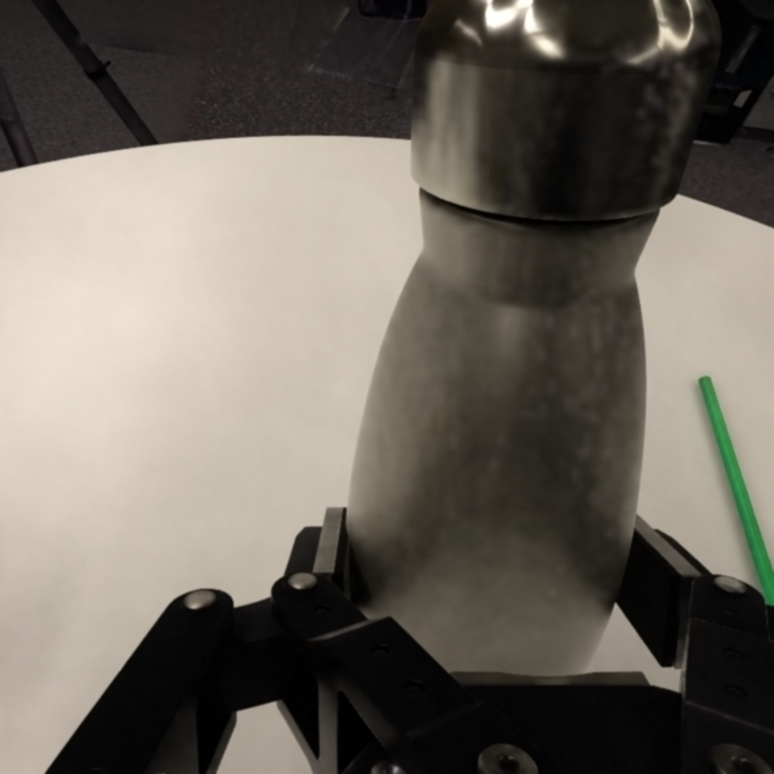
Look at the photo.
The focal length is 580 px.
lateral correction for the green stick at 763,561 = 18.3cm to the right
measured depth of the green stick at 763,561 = 31.2cm
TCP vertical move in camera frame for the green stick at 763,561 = down
